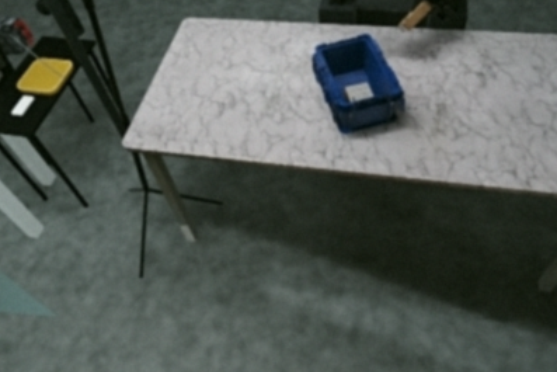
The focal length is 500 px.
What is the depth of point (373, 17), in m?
2.183
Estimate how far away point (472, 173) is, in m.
1.474
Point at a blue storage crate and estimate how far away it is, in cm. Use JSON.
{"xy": [343, 58], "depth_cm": 173.1}
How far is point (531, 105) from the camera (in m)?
1.612
